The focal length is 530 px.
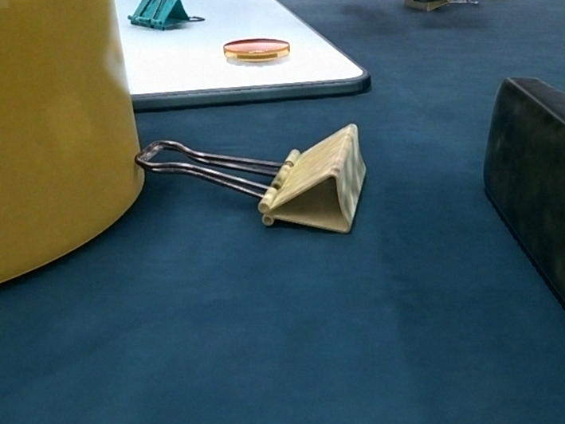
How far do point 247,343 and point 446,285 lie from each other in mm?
39

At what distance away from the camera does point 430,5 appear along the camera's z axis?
396mm

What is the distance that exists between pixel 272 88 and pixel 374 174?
0.075 m

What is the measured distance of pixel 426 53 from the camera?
10.69 inches

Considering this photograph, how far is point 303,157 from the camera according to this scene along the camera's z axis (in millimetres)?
141

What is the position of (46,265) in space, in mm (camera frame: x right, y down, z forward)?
(-48, 11, 113)

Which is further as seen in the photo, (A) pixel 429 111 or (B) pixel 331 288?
(A) pixel 429 111

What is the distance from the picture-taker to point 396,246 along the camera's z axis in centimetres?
11.2

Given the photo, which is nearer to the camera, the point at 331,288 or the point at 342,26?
the point at 331,288

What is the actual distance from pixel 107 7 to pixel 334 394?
0.091 m

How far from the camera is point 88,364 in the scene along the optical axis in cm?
8.6

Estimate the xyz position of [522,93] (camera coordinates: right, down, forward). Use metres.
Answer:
(0.050, -0.025, 0.108)

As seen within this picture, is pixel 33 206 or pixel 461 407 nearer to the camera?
pixel 461 407

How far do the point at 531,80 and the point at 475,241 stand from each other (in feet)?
0.123

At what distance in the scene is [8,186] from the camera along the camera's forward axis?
0.100 meters

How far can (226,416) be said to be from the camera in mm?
75

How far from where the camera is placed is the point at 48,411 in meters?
0.078

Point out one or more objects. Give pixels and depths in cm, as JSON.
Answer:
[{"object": "yellow binder clip", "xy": [312, 194], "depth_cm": 13.0}, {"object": "teal binder clip", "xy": [147, 9], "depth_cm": 32.1}, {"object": "orange magnet", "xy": [270, 53], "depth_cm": 23.0}]
